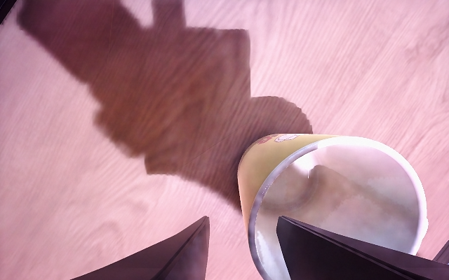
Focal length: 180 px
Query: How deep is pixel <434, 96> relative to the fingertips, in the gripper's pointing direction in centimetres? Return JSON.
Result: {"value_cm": 9.5}
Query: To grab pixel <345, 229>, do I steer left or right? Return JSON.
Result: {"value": "right"}
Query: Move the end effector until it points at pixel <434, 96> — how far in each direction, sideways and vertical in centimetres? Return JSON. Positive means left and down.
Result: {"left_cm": -17.6, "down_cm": -4.3}
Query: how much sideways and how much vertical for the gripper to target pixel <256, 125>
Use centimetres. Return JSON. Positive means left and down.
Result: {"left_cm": -1.7, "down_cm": -2.2}
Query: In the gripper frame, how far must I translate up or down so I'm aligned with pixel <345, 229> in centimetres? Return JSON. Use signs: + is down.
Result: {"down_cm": 2.2}
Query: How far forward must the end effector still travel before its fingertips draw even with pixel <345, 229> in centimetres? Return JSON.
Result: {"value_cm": 1.2}
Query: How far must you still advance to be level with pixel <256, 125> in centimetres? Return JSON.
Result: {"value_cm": 7.7}
